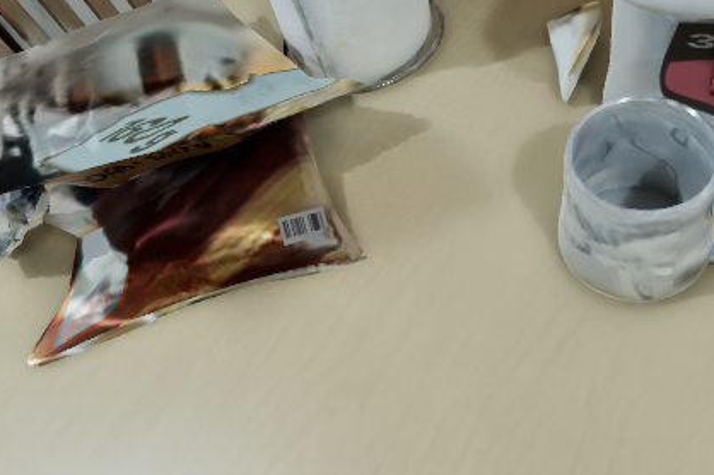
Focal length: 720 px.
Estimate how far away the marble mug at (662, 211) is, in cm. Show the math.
True span ≈ 13.4 cm
Endpoints: (620, 97), (689, 284)
Span in the image = √((689 - 620)² + (284 - 97)²) = 199 px
Distance = focal length × true span / span in the image = 720 × 13.4 / 199 = 48.5 cm
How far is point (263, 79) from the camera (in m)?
0.607
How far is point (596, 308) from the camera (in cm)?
50.5
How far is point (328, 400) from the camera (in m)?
0.505
